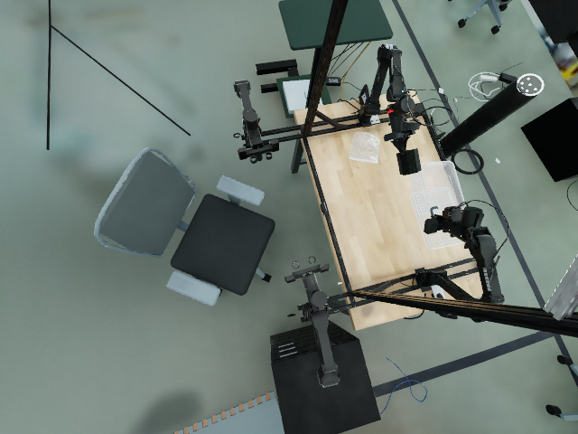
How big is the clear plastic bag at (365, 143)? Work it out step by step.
Physical span ~ 15.5 cm
Edge pixels: (363, 161), (367, 133)
Span in the image = sqrt((367 - 363)**2 + (161 - 133)**2) = 28 px
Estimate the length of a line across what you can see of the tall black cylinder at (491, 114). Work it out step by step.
Physical span ~ 14.6 cm
Edge pixels: (483, 104), (497, 123)
Span in the image = sqrt((497 - 483)**2 + (123 - 104)**2) = 24 px
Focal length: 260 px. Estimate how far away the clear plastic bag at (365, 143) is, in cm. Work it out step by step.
Depth = focal length * physical span / span in the image = 260 * 15.5 / 28 = 143.9 cm
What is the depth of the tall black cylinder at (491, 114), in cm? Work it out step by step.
Depth = focal length * physical span / span in the image = 260 * 14.6 / 24 = 158.2 cm
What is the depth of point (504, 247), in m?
2.169
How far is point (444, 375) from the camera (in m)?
1.887
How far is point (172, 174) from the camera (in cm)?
123.8
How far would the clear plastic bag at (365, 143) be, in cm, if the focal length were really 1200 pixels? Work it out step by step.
Depth = focal length * physical span / span in the image = 1200 * 15.5 / 28 = 664.3 cm
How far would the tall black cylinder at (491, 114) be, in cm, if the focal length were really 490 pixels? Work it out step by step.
Depth = focal length * physical span / span in the image = 490 * 14.6 / 24 = 298.1 cm
